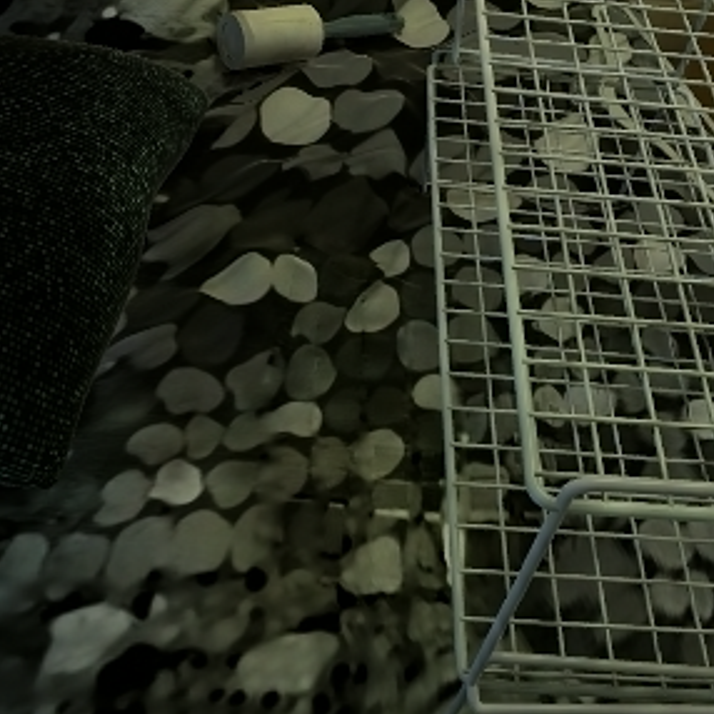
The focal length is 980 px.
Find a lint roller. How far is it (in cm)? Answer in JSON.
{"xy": [240, 43], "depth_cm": 103.3}
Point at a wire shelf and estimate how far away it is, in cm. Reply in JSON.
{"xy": [520, 710], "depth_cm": 49.6}
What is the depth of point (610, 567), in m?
0.73
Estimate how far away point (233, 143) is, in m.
0.99
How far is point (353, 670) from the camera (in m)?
0.65
